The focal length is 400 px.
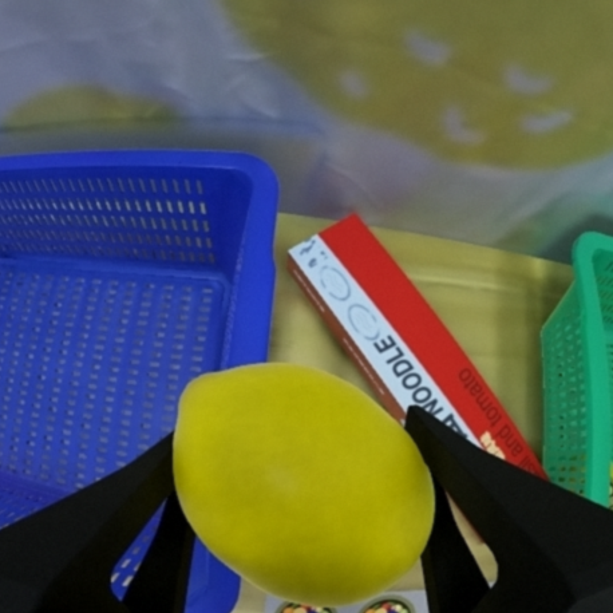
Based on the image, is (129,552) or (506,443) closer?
(129,552)

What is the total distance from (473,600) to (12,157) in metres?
0.333

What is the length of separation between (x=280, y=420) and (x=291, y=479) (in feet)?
0.039

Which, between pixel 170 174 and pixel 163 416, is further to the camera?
pixel 163 416

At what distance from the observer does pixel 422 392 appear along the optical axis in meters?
0.266

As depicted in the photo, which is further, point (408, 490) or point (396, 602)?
point (396, 602)

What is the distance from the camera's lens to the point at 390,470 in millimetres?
77

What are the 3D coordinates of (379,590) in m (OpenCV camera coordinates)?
(0.017, 0.065, 0.074)

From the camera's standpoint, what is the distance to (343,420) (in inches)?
3.11

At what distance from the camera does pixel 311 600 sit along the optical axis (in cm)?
7.2

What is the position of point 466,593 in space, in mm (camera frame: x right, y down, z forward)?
(38, 68, 73)

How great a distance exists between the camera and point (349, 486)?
72mm

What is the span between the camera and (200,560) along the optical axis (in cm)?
17.8

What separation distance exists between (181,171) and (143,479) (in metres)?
0.197

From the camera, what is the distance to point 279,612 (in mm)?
232

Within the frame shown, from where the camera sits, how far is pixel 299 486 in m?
0.069

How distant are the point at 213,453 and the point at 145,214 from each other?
0.223 m

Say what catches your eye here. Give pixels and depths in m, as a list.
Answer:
- yellow lemon [323, 482]: 0.070 m
- blue plastic basket [75, 376]: 0.272 m
